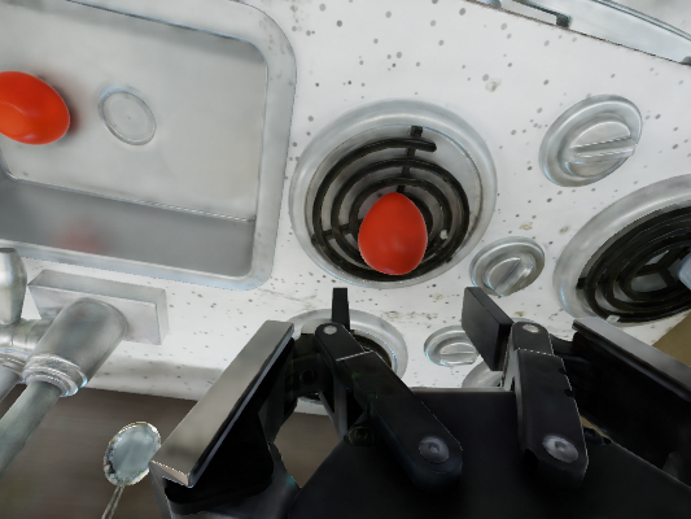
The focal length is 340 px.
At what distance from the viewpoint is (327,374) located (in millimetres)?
118

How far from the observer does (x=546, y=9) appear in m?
0.28

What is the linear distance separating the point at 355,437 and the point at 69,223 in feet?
0.96

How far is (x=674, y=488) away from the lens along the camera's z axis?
0.07m

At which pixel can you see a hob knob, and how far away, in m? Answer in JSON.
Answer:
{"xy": [514, 275], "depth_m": 0.247}

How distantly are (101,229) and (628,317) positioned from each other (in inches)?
16.58

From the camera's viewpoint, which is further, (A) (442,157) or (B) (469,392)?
(A) (442,157)

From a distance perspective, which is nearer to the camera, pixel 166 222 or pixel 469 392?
pixel 469 392

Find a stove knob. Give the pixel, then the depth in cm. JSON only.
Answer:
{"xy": [604, 135], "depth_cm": 19.3}

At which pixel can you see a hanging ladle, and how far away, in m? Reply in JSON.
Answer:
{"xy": [134, 452], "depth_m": 0.263}

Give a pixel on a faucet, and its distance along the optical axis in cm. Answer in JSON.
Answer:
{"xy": [31, 415], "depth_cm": 19.7}

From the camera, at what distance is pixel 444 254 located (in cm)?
23.4

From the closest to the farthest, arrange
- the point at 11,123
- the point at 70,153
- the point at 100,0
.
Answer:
the point at 100,0 < the point at 11,123 < the point at 70,153

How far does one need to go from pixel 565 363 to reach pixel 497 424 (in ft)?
0.17

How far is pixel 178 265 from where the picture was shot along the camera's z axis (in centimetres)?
25.8

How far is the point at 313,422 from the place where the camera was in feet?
1.26

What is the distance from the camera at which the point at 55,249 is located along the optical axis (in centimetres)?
24.3

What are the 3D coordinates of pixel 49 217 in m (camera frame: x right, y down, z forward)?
(-0.231, -0.033, 0.261)

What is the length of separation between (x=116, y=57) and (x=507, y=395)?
29.9cm

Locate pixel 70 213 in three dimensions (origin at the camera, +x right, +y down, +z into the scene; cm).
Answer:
(-22.1, -3.7, 26.9)

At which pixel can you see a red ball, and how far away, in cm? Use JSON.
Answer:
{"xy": [29, 121], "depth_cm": 22.1}

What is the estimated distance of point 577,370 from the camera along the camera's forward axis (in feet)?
0.38
